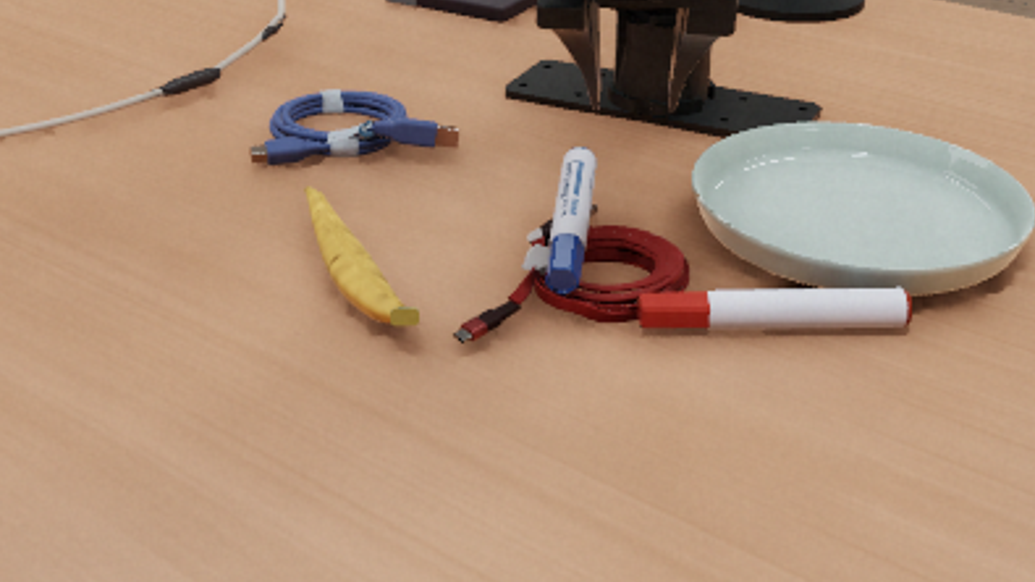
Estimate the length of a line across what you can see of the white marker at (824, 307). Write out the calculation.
Physical size ≈ 9.4 cm
Edge pixels: (710, 310), (911, 306)
Size in the image = √((911 - 710)² + (310 - 306)²) = 201 px
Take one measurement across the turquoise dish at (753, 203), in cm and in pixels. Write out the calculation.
Physical size ≈ 17.7 cm
Edge pixels: (694, 193), (1034, 222)
Size in the image = √((1034 - 694)² + (222 - 193)²) = 341 px
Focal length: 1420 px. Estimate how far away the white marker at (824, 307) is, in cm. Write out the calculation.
Depth = focal length × physical size / size in the image = 1420 × 9.4 / 201 = 66.4 cm
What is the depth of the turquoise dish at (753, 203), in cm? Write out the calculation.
Depth = focal length × physical size / size in the image = 1420 × 17.7 / 341 = 73.7 cm
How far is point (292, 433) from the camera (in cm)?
58.5
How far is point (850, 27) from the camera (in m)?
1.083
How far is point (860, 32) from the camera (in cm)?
107.2
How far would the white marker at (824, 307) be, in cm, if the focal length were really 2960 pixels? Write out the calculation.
Depth = focal length × physical size / size in the image = 2960 × 9.4 / 201 = 138.4 cm
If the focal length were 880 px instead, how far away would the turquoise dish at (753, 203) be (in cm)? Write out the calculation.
Depth = focal length × physical size / size in the image = 880 × 17.7 / 341 = 45.7 cm
